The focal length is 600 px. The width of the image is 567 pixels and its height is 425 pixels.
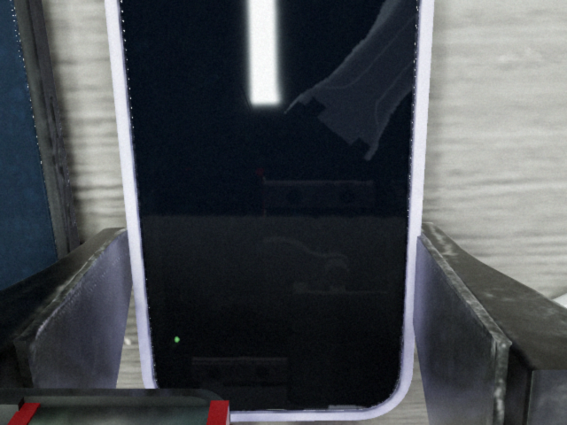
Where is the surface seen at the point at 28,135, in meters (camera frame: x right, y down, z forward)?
(-0.067, -0.021, 0.159)

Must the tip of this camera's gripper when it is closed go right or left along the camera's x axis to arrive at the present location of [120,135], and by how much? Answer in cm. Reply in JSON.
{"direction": "left", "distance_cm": 3.8}

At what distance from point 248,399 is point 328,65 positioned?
0.095 m

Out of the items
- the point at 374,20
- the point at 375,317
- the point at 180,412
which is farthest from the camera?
the point at 375,317

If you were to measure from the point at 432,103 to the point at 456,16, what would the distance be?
0.024 metres

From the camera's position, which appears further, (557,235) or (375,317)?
(557,235)

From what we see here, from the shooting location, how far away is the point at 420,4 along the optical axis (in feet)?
0.452

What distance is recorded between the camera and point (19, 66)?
152mm

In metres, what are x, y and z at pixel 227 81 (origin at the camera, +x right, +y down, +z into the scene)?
(-0.013, -0.031, 0.143)

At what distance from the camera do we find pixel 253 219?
0.503 ft

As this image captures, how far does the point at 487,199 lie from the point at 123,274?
0.109 metres

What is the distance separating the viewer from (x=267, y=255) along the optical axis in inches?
6.16

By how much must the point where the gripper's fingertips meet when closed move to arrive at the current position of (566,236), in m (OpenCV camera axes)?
(0.091, -0.010, 0.016)

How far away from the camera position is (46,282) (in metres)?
0.127

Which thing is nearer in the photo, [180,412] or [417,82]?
[180,412]

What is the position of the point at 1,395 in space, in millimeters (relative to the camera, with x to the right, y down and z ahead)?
(-41, 27, 88)

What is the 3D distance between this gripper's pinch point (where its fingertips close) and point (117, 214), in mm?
52

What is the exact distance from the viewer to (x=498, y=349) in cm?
10.2

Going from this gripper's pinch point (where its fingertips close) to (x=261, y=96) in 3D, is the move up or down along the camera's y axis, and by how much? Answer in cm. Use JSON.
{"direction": "up", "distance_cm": 4.6}

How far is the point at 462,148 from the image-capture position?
17.6 cm

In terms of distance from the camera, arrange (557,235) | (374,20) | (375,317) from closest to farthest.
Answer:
(374,20)
(375,317)
(557,235)

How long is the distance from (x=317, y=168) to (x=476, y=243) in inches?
2.67

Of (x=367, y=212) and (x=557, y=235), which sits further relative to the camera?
(x=557, y=235)

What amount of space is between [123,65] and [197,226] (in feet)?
0.141

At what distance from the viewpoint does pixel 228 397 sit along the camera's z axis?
0.557 ft

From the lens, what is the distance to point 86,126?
6.76 inches

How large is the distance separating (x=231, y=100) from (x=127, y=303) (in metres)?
0.062
